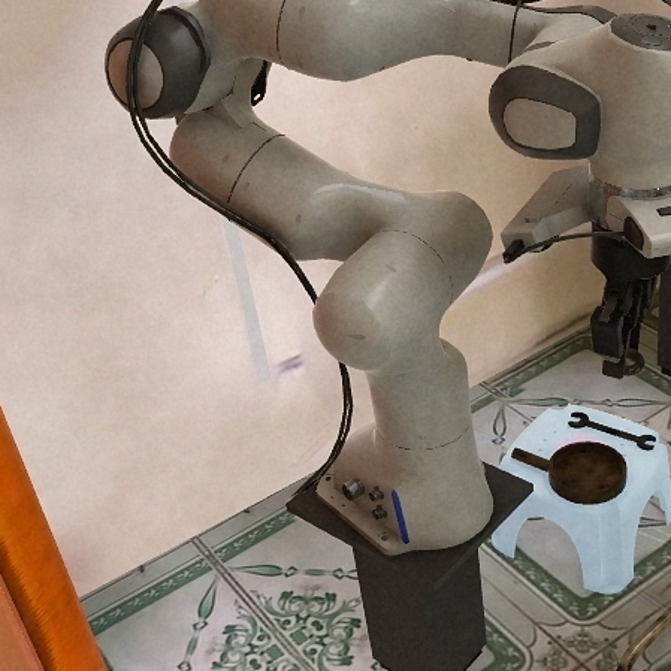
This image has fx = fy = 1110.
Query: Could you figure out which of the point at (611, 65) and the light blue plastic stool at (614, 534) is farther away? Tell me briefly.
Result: That's the light blue plastic stool at (614, 534).
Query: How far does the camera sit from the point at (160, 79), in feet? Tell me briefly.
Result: 3.6 feet or so.
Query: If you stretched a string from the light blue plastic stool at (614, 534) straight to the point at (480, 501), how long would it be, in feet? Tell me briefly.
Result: My estimate is 1.2 feet.
